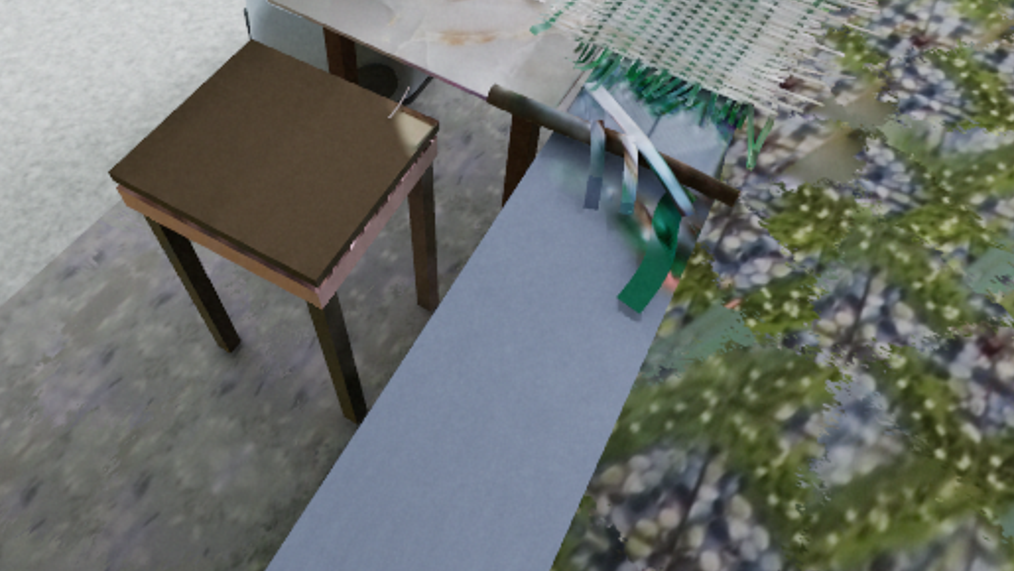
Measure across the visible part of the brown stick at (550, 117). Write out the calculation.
True span ≈ 16.4 cm
Opposite edges: (488, 92), (590, 134)
Span in pixels = √((590 - 488)² + (134 - 92)²) = 110 px
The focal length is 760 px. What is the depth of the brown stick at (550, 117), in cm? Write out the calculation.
Distance = focal length × true span / span in pixels = 760 × 16.4 / 110 = 113.3 cm
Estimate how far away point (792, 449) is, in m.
1.598
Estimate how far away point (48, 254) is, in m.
1.852
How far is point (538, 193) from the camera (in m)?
1.048
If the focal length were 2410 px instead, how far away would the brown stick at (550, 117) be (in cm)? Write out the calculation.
Distance = focal length × true span / span in pixels = 2410 × 16.4 / 110 = 359.3 cm
